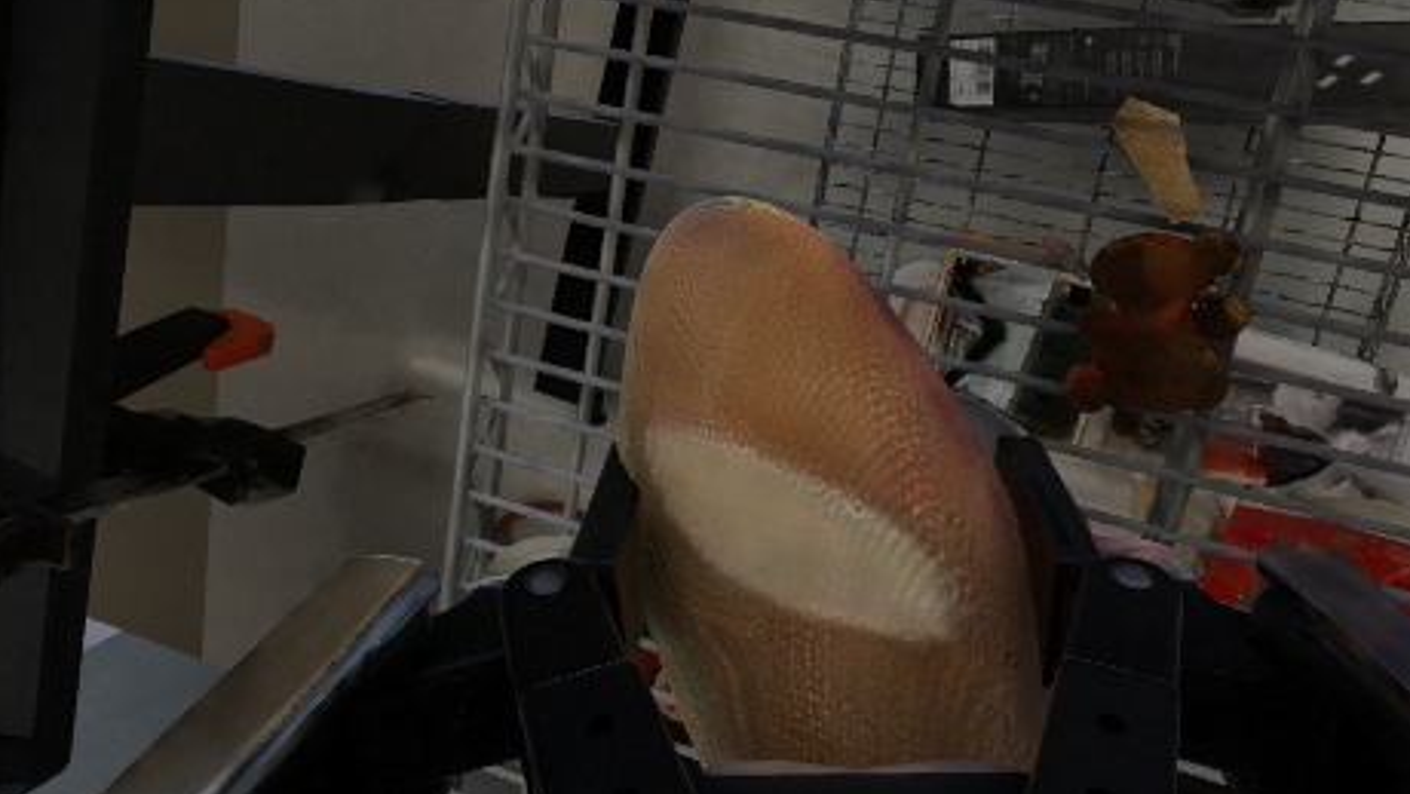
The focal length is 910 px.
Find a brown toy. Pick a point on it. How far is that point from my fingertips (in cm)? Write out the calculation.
Where the fingertips would meet: at (826, 472), depth ≈ 16.1 cm
Brown toy: at (1147, 378), depth ≈ 27.1 cm
Forward = object depth - fingertip depth = 27.1 - 16.1 = 11.0 cm
Right of the fingertips ≈ 10.0 cm
Down from the fingertips ≈ -1.0 cm
Total distance = sqrt(forward^2 + right^2 + down^2) = sqrt(11.0^2 + 10.0^2 + (-1.0)^2) = 14.9 cm
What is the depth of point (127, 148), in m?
0.349
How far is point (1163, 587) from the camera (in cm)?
11.0
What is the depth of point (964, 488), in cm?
12.9
